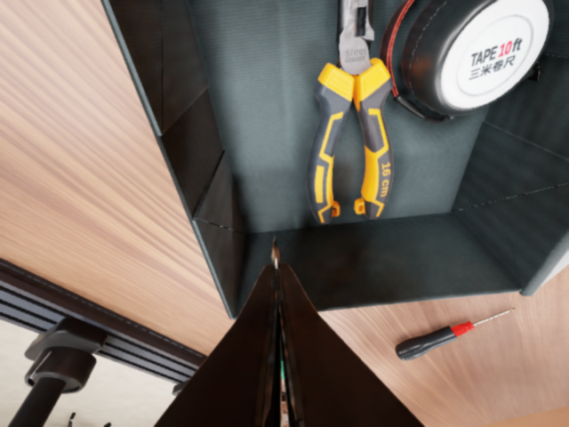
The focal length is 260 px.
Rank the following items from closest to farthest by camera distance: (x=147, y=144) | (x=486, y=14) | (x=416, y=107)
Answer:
(x=486, y=14), (x=416, y=107), (x=147, y=144)

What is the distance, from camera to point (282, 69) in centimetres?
14.7

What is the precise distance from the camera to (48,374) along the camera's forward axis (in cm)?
24.5

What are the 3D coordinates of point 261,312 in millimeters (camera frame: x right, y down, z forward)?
(-5, 24, 63)

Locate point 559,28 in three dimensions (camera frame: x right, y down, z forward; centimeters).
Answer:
(12.6, -8.5, 11.9)

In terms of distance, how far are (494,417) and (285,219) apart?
0.741 metres

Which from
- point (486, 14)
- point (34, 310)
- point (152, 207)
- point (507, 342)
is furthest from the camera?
point (507, 342)

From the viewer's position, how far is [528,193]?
0.472 ft

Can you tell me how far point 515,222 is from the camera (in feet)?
0.505

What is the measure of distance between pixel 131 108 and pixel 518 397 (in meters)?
0.769

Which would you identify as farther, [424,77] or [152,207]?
[152,207]

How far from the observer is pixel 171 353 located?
0.307 meters

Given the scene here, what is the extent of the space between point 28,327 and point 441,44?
400 millimetres

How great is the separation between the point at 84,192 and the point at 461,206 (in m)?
0.282

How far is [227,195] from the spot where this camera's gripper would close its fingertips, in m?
0.086

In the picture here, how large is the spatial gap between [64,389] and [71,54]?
12.28 inches

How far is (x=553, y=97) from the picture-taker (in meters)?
0.126

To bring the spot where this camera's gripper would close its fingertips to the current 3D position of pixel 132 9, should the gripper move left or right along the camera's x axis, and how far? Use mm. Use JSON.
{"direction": "left", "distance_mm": 43}

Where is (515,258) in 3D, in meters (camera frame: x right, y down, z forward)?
(0.139, 0.027, 0.157)

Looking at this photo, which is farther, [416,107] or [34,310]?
[34,310]

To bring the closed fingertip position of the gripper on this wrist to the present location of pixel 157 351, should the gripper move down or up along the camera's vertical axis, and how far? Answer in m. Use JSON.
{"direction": "down", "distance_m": 0.135}

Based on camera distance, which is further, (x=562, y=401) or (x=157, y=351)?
(x=562, y=401)

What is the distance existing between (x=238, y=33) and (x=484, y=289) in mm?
200

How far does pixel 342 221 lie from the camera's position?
8.47 inches

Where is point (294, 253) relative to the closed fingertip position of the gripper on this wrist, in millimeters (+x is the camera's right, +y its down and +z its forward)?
(10, 6, 97)

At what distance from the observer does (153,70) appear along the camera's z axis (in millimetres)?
87

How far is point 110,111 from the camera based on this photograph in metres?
0.158
